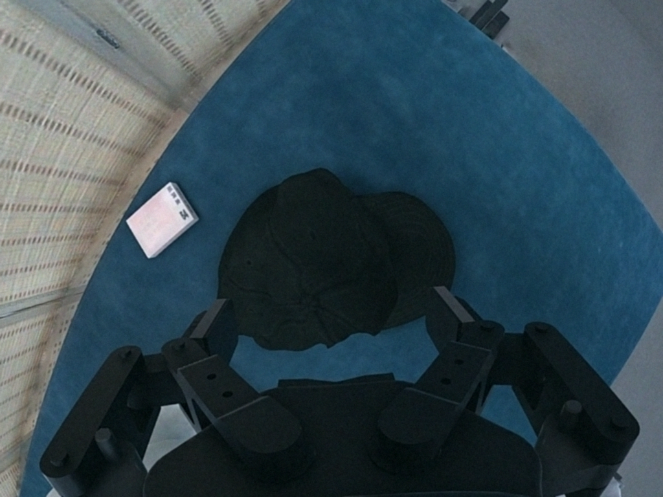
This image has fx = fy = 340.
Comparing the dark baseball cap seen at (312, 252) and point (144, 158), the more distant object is point (144, 158).
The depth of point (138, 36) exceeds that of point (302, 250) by 5.1 cm.
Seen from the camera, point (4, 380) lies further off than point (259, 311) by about 18.7 cm.
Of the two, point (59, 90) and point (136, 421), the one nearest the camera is point (136, 421).
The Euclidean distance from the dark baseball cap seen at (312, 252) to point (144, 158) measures 44.7 cm.
